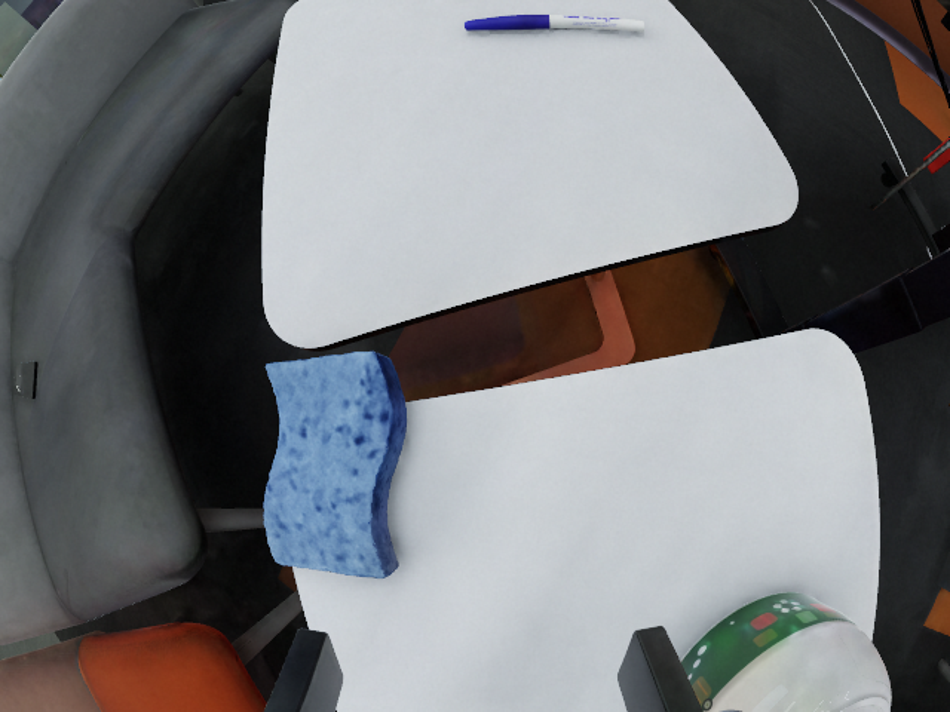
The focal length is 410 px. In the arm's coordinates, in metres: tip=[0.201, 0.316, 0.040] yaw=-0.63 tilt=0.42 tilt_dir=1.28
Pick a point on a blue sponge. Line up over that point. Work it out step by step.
Blue sponge: pixel (345, 511)
Spot straight below the gripper: (509, 536)
Error right in the image ≈ -0.077 m
Error up in the image ≈ 0.013 m
Image right, in the arm's axes = (cos(yaw), sin(yaw)) = (cos(-0.63), sin(-0.63)) = (0.808, -0.589)
Image up, in the arm's axes = (-sin(yaw), cos(yaw)) = (0.589, 0.808)
Move = error right · image right + error up · image up = -0.077 · (0.808, -0.589) + 0.013 · (0.589, 0.808) = (-0.055, 0.056) m
Goal = tip + move = (0.201, 0.316) + (-0.055, 0.056) = (0.146, 0.372) m
Length of the move = √((-0.055)² + 0.056²) = 0.078 m
Already lined up (within 0.02 m)? 0.078 ≥ 0.02, so no
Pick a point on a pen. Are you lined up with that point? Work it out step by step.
Pen: pixel (572, 21)
Spot straight below the gripper: (509, 536)
Error right in the image ≈ 0.057 m
Error up in the image ≈ 0.341 m
Image right, in the arm's axes = (cos(yaw), sin(yaw)) = (cos(-0.63), sin(-0.63)) = (0.808, -0.589)
Image up, in the arm's axes = (-sin(yaw), cos(yaw)) = (0.589, 0.808)
Move = error right · image right + error up · image up = 0.057 · (0.808, -0.589) + 0.341 · (0.589, 0.808) = (0.247, 0.242) m
Goal = tip + move = (0.201, 0.316) + (0.247, 0.242) = (0.448, 0.558) m
Length of the move = √(0.247² + 0.242²) = 0.346 m
Lined up (within 0.02 m)? 0.346 ≥ 0.02, so no
